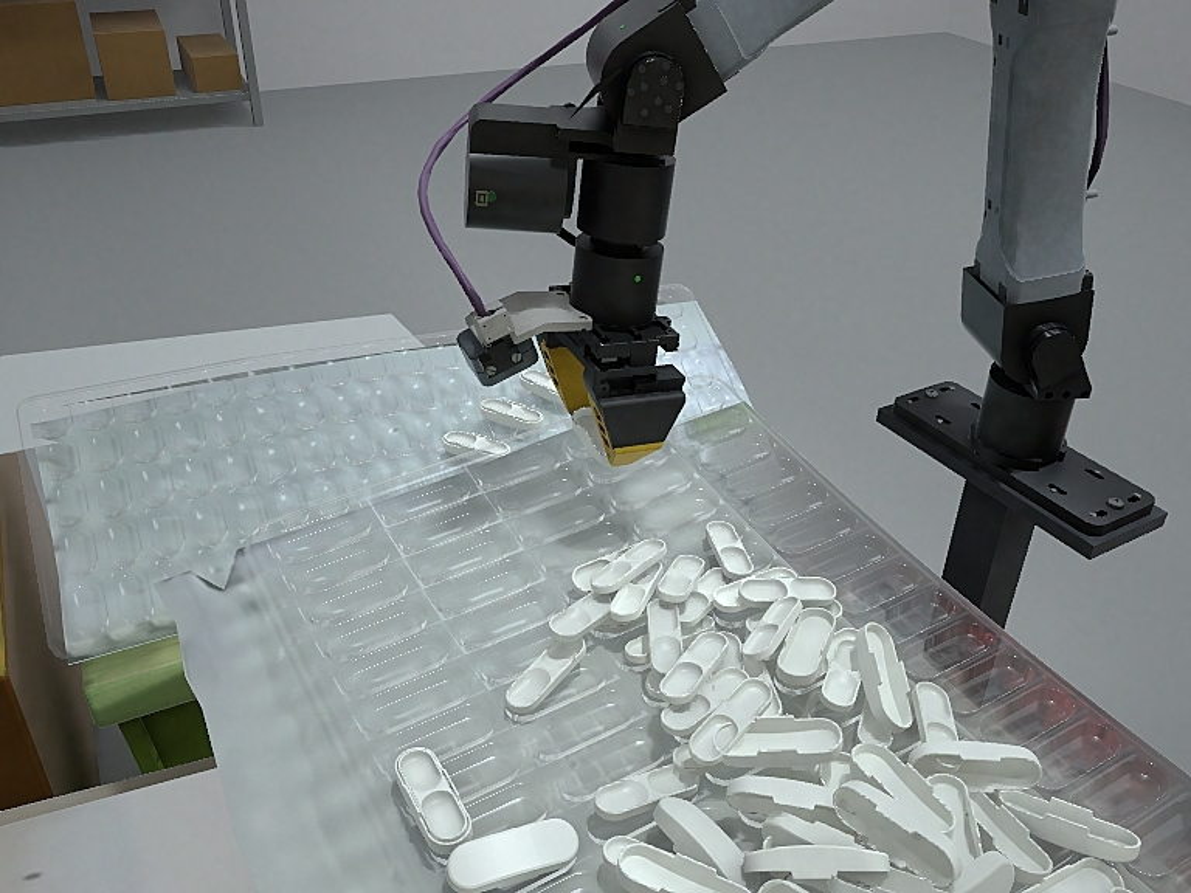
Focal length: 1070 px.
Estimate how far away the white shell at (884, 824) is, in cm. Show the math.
Actual size ≈ 7.1 cm
Endpoints: (835, 789), (959, 878)
Size in pixels = √((959 − 835)² + (878 − 789)²) = 153 px
Depth = focal length × actual size / size in pixels = 1070 × 7.1 / 153 = 49.7 cm
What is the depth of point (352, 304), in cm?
243.8
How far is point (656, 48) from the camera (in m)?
0.59
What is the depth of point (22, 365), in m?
1.17
